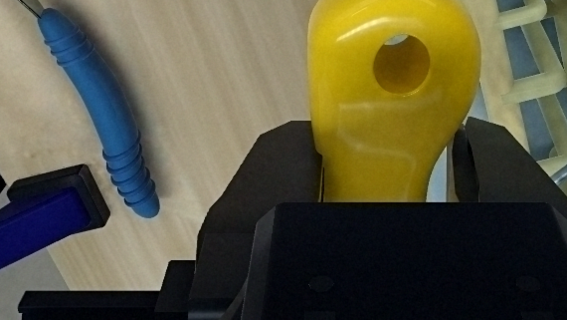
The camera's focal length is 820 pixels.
**Question:** Camera distance of the blue handled fork? Round it. Write numbers in words.
**Answer:** twenty-eight centimetres

**Question:** Tell me whether the blue handled fork sits left of the fingers.
**Answer:** yes

